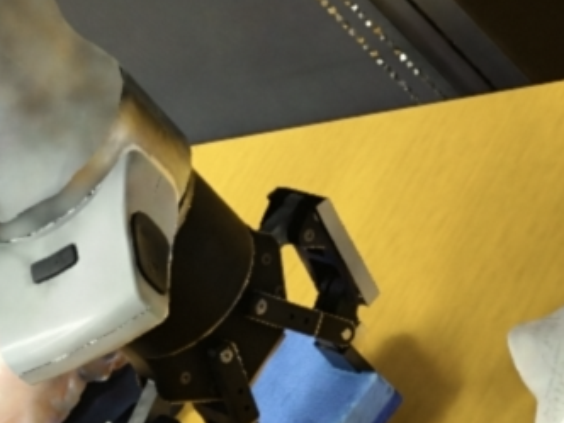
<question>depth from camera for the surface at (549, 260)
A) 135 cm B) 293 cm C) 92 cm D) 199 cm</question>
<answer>C</answer>
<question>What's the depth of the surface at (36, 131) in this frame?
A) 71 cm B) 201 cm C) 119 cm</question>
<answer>A</answer>
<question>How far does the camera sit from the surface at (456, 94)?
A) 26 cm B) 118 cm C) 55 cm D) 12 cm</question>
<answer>B</answer>
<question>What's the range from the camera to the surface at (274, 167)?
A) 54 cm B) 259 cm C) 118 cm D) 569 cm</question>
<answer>C</answer>
